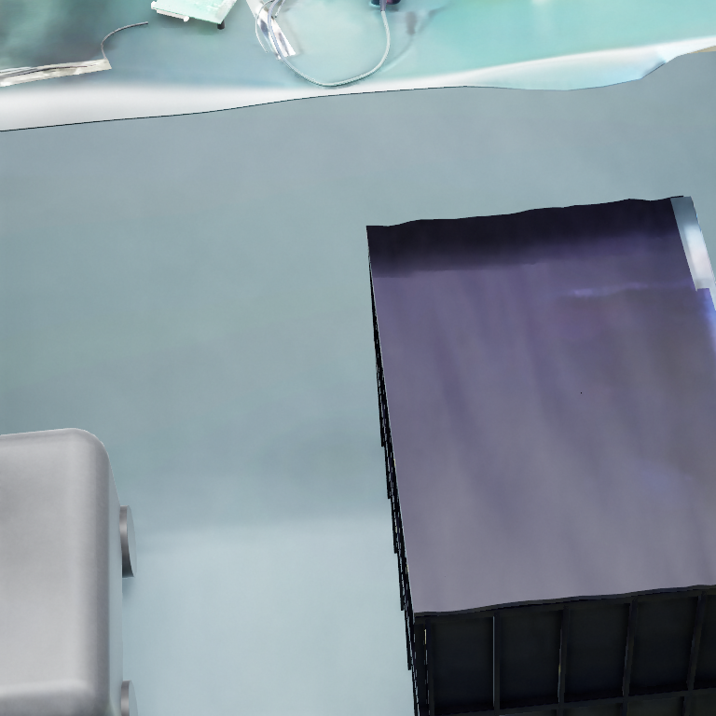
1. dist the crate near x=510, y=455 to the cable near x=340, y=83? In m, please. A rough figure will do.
Around 0.5 meters
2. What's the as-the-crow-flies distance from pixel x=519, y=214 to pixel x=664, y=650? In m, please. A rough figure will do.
Around 0.6 meters
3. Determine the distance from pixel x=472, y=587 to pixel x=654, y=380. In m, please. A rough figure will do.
Around 0.4 meters
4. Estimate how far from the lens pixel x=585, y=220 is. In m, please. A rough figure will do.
Around 2.6 meters
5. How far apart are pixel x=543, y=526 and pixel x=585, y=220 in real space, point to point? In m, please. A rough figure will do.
Around 0.5 meters
